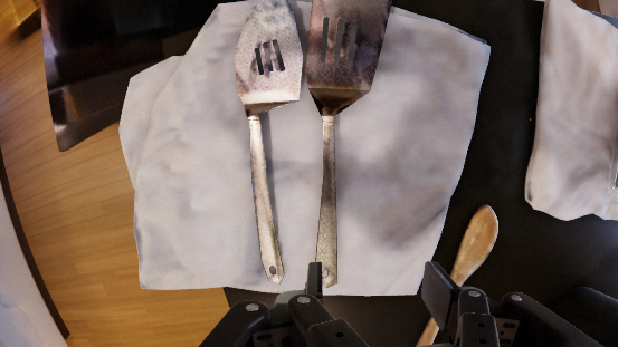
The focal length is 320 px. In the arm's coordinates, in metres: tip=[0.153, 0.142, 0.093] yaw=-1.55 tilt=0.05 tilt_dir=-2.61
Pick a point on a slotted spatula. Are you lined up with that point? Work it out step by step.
Slotted spatula: at (367, 3)
Going straight down, the gripper lands at: (346, 208)
Offset right in the picture ≈ 0.008 m
Offset up in the picture ≈ 0.168 m
Picture right, in the arm's axes = (cos(yaw), sin(yaw)) = (cos(-1.55), sin(-1.55)) = (0.021, -1.000)
Picture up, in the arm's axes = (-sin(yaw), cos(yaw)) = (1.000, 0.021)
Move = offset right · picture right + offset up · picture up = 0.008 · (0.021, -1.000) + 0.168 · (1.000, 0.021) = (0.168, -0.004) m
Target = tip + move = (0.153, 0.142) + (0.168, -0.004) = (0.321, 0.138) m
Distance to move = √(0.168² + (-0.004)²) = 0.168 m
Lined up (within 0.02 m)? 0.168 ≥ 0.02, so no
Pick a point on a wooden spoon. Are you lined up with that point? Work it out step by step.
Wooden spoon: at (477, 249)
Going straight down, the gripper lands at: (346, 208)
Offset right in the picture ≈ 0.143 m
Offset up in the picture ≈ -0.045 m
Picture right, in the arm's axes = (cos(yaw), sin(yaw)) = (cos(-1.55), sin(-1.55)) = (0.021, -1.000)
Picture up, in the arm's axes = (-sin(yaw), cos(yaw)) = (1.000, 0.021)
Move = offset right · picture right + offset up · picture up = 0.143 · (0.021, -1.000) + (-0.045) · (1.000, 0.021) = (-0.042, -0.144) m
Target = tip + move = (0.153, 0.142) + (-0.042, -0.144) = (0.111, -0.002) m
Distance to move = √((-0.042)² + (-0.144)²) = 0.150 m
Lined up (within 0.02 m)? 0.150 ≥ 0.02, so no
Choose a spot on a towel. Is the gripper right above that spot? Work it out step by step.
Towel: at (585, 54)
Going straight down, the gripper lands at: (346, 208)
Offset right in the picture ≈ 0.269 m
Offset up in the picture ≈ 0.183 m
Picture right, in the arm's axes = (cos(yaw), sin(yaw)) = (cos(-1.55), sin(-1.55)) = (0.021, -1.000)
Picture up, in the arm's axes = (-sin(yaw), cos(yaw)) = (1.000, 0.021)
Move = offset right · picture right + offset up · picture up = 0.269 · (0.021, -1.000) + 0.183 · (1.000, 0.021) = (0.189, -0.265) m
Target = tip + move = (0.153, 0.142) + (0.189, -0.265) = (0.342, -0.123) m
Distance to move = √(0.189² + (-0.265)²) = 0.325 m
Lined up (within 0.02 m)? 0.325 ≥ 0.02, so no
